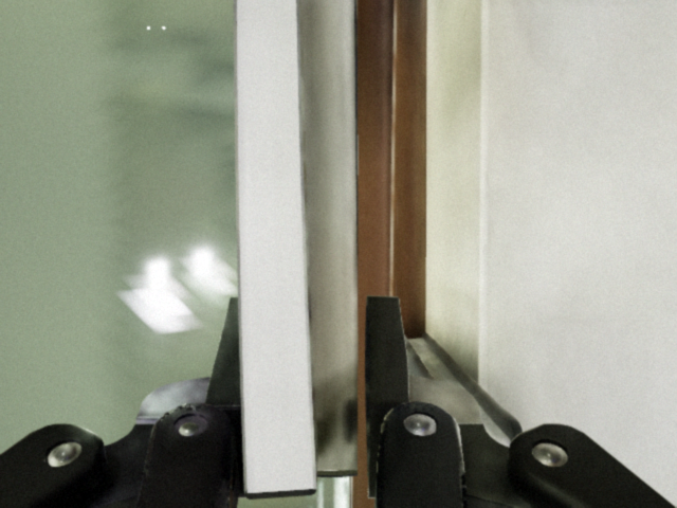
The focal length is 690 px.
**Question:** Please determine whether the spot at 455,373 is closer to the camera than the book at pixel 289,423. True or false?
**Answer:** False.

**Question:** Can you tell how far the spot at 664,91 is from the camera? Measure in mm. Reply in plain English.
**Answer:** The distance from the camera to the spot at 664,91 is 253 mm.

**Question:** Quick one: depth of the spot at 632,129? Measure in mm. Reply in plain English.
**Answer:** The depth of the spot at 632,129 is 254 mm.

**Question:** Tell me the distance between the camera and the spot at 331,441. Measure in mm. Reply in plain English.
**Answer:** The camera depth at the spot at 331,441 is 128 mm.

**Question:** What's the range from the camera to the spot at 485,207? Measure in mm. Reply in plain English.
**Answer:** The spot at 485,207 sits 255 mm from the camera.

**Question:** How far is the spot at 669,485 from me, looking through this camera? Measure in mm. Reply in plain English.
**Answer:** The spot at 669,485 has a depth from the camera of 259 mm.

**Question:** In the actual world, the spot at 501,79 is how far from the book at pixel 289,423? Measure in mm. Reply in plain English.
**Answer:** The vector from the spot at 501,79 to the book at pixel 289,423 has a length of 191 mm.

